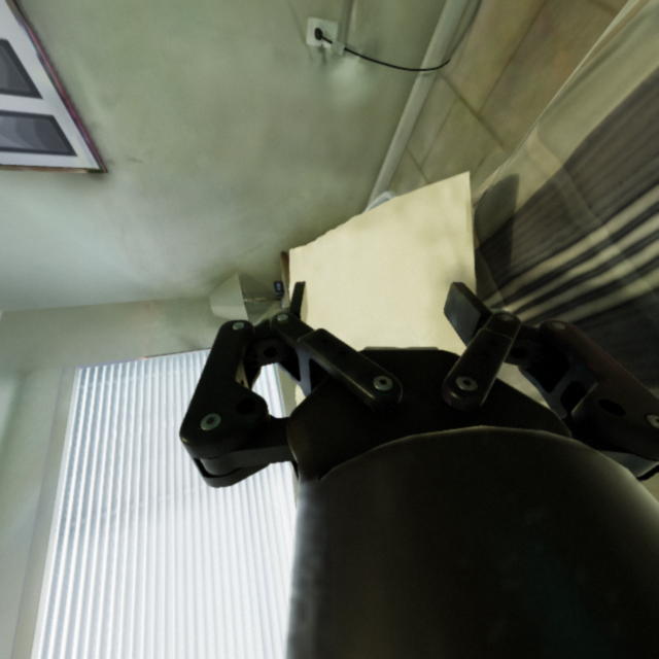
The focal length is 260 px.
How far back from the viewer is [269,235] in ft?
5.59

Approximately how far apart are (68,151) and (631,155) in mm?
1646

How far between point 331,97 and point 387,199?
1.581 ft

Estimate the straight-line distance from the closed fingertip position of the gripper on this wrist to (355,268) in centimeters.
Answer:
16.9

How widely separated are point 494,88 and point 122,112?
1371 millimetres

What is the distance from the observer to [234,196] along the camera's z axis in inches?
55.18

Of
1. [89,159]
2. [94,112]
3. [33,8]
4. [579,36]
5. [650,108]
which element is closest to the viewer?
[650,108]

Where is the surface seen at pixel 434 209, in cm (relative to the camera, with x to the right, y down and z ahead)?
(8.8, -10.1, 21.7)

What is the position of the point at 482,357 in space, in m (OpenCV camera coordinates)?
(0.051, 0.010, 0.087)

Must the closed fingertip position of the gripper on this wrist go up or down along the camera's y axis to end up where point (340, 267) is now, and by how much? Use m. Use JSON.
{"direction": "up", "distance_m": 0.061}

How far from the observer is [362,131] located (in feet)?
4.16

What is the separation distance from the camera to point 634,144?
0.485 feet

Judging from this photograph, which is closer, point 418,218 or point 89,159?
point 418,218

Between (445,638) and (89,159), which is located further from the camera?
(89,159)

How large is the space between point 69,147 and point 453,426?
163.2 cm

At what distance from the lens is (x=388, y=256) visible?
0.27 metres

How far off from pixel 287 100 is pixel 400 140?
1.981 ft

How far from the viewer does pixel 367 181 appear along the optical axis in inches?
60.05

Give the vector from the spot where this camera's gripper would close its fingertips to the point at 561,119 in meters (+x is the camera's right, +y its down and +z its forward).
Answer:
(0.142, -0.127, 0.021)

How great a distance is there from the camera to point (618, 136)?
0.15 meters

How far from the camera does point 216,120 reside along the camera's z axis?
1.09 metres

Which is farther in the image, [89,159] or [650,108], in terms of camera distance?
[89,159]

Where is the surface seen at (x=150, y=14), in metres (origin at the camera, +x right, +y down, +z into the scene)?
(-0.557, -0.980, 0.806)

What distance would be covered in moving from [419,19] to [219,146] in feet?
3.02

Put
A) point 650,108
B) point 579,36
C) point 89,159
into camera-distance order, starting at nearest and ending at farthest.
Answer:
point 650,108 < point 579,36 < point 89,159

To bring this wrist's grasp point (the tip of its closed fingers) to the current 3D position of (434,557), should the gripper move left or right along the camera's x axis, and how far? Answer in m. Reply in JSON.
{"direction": "left", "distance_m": 0.016}

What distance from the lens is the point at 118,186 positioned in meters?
1.22
